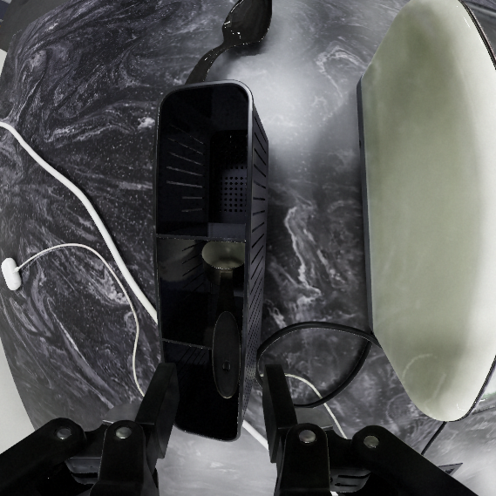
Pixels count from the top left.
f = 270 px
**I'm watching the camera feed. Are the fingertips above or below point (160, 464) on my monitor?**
Above

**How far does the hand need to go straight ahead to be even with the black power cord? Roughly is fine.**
Around 0.12 m

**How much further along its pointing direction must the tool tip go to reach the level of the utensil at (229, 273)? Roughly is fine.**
Around 0.11 m

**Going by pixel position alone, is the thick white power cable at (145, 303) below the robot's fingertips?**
No

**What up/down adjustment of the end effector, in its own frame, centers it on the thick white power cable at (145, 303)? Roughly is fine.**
0.04 m down

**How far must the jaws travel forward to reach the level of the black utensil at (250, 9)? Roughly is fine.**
Around 0.15 m

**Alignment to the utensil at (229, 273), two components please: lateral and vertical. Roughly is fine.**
0.00 m to the right; 0.02 m up

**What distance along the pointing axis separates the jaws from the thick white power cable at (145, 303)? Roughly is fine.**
Around 0.18 m

